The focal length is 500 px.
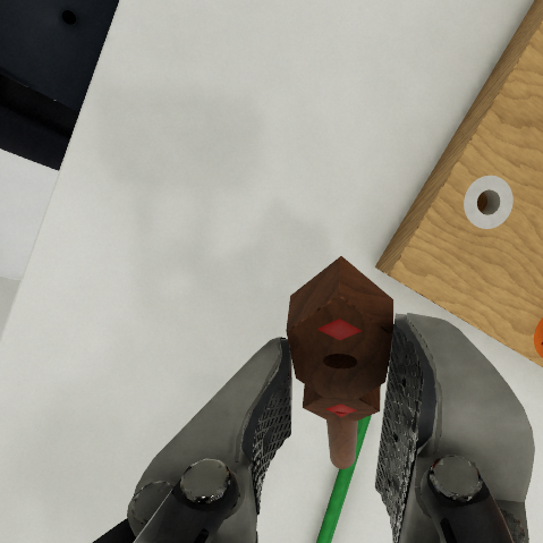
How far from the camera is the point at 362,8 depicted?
9.28 inches

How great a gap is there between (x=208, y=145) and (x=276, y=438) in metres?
0.16

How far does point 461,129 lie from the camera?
0.24 m

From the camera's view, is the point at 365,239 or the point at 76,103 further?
the point at 76,103

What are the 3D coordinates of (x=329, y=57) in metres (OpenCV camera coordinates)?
(0.029, -0.098, 0.238)

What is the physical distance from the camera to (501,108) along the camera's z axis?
21.5 centimetres

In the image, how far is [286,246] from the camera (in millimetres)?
250

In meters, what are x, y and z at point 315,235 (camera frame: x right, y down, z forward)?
(0.024, -0.017, 0.250)

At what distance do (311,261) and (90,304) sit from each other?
10.7 cm

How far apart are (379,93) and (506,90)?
58 mm

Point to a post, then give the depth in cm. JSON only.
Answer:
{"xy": [325, 356], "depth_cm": 12.5}

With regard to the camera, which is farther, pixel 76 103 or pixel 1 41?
pixel 76 103

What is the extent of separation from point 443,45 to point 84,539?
0.31 metres

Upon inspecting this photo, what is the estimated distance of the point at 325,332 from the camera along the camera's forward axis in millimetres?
110

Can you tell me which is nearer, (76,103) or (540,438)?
(540,438)

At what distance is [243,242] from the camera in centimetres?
24.9

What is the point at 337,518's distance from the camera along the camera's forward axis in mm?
262

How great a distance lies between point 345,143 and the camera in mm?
244
